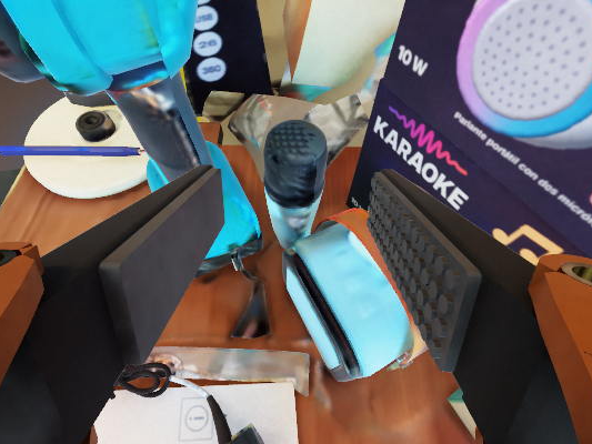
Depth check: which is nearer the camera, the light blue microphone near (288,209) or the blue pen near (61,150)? It's the light blue microphone.
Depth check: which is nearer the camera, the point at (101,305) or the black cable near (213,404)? It's the point at (101,305).
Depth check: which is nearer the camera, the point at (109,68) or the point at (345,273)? It's the point at (109,68).
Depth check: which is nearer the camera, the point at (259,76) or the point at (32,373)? It's the point at (32,373).
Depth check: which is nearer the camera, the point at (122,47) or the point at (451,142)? It's the point at (122,47).
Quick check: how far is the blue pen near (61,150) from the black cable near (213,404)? My estimate is 26.6 cm.
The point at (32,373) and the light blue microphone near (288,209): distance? I'd say 16.2 cm.
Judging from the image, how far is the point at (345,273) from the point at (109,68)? 14.0 cm
